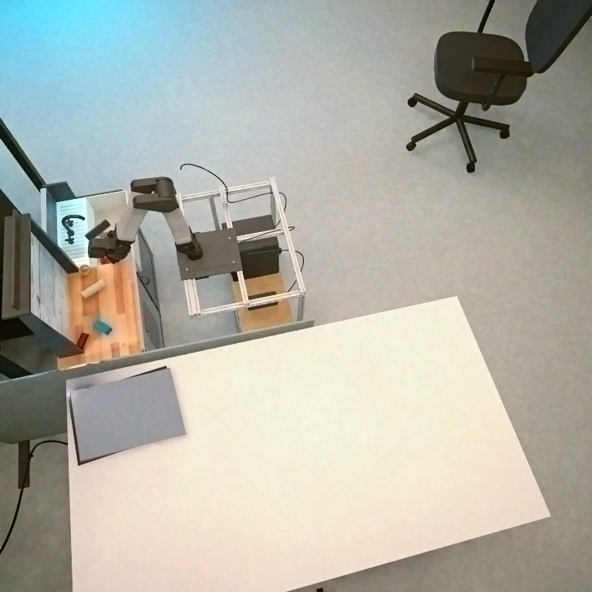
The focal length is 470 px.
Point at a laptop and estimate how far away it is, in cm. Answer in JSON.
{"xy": [116, 408], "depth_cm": 140.6}
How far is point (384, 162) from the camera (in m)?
2.773
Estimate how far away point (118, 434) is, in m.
1.374
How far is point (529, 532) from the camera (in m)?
1.938
